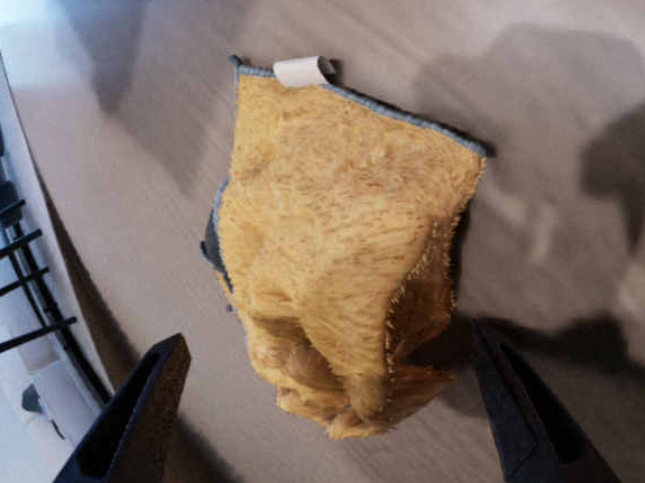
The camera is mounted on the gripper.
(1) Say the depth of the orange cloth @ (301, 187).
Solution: 9.8cm
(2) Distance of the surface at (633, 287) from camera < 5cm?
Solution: No
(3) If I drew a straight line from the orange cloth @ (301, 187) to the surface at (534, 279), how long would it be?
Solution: 7.5cm
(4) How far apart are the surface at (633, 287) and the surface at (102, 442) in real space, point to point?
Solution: 14.8cm
